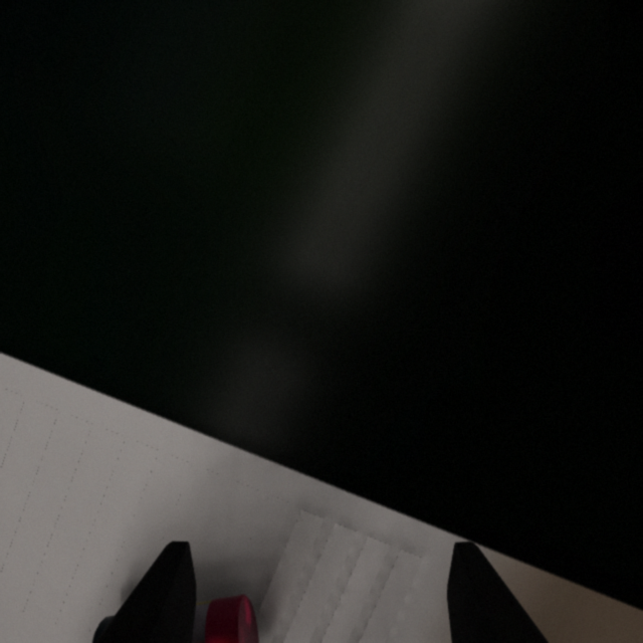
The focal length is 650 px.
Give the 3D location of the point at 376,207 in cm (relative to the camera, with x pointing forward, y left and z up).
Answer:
(14.8, -1.3, 2.6)

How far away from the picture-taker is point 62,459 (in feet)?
0.510

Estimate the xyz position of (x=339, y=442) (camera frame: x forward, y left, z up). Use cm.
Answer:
(15.6, -0.4, -2.9)

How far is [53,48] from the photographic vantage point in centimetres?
14.6

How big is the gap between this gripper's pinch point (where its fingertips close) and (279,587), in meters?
0.054

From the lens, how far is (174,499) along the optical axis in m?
0.156

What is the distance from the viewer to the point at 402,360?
15.3 cm

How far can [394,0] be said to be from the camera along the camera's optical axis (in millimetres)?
143

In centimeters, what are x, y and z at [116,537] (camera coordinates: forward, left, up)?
(15.8, 5.0, -5.2)

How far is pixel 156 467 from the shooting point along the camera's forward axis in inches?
6.11

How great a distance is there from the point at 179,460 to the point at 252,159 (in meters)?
0.073

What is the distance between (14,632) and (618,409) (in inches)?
6.19

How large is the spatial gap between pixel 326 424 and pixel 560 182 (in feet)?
0.254

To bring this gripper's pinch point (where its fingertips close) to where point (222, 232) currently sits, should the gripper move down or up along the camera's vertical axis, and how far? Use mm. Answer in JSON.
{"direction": "up", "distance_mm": 61}

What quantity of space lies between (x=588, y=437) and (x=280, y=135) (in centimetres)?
10.1

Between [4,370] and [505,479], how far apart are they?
0.400ft

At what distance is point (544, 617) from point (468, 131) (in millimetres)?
117

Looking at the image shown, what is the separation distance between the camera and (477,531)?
157 millimetres

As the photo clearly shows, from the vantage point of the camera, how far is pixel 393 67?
0.474ft

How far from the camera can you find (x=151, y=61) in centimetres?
14.6

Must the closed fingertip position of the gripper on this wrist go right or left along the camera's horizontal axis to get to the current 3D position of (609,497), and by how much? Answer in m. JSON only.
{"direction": "right", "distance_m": 0.069}

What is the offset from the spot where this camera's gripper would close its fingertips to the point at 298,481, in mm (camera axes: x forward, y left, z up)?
(45, 5, 3)
